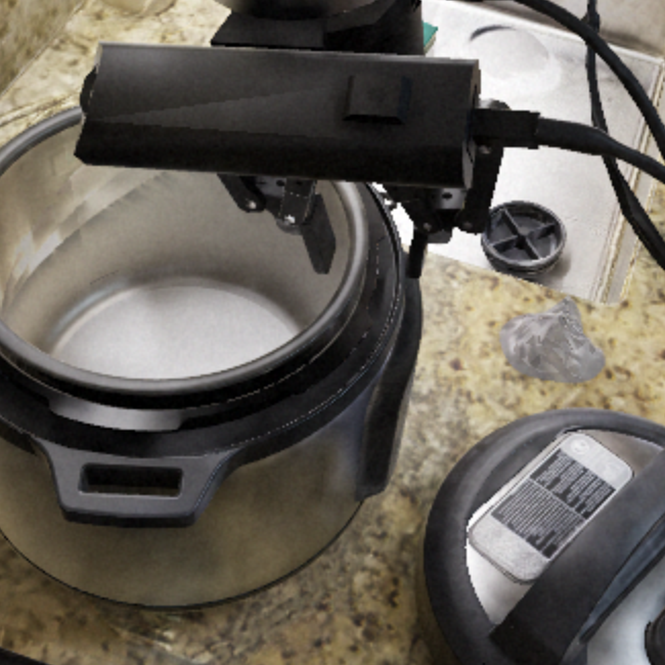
Seen from the camera, of the surface at column 571, row 39 and the cooker lid at column 610, row 592 the further one is the surface at column 571, row 39.
The camera is separated from the surface at column 471, row 105 by 34.7 centimeters.
Measured from the camera, the surface at column 418, row 655 is 63.2 centimeters away.
The depth of the surface at column 449, row 228 is 49.8 centimeters.
Relative to the camera, the surface at column 498, row 52 sits at a depth of 121.6 centimeters.
The distance between the lens and the surface at column 663, row 481 is 59.3 centimeters.
